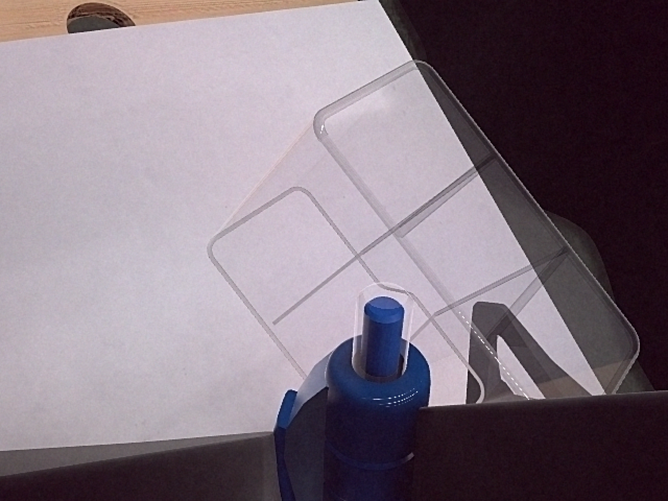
Query: How much distance lies between the blue click pen at pixel (380, 379) and the surface at (304, 397), point to point?
Result: 10 millimetres.
Query: Straight-line distance, the surface at (190, 207) to the surface at (181, 118)?
Result: 67 millimetres.
Query: closer one? the surface at (72, 51) / the blue click pen at pixel (380, 379)
Result: The blue click pen at pixel (380, 379).
